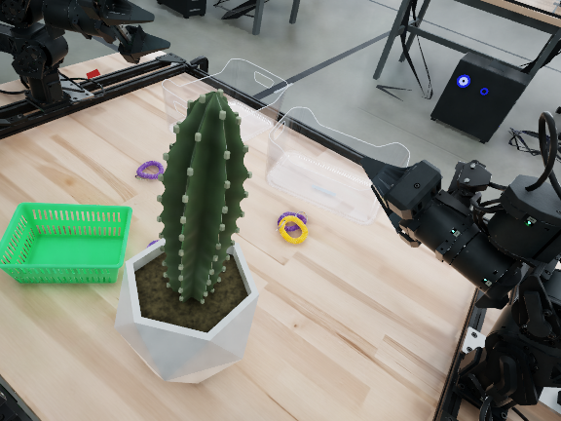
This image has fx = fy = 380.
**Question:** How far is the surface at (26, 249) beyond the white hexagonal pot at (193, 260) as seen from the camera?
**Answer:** 19.3 centimetres

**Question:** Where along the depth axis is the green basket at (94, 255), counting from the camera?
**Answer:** 56.2 centimetres

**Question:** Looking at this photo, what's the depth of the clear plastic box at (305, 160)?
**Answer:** 84.6 centimetres

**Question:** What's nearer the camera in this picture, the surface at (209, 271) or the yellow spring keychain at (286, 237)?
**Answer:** The surface at (209, 271)

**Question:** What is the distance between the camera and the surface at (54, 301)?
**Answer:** 50.2 centimetres

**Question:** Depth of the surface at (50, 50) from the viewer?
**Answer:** 68.1 centimetres

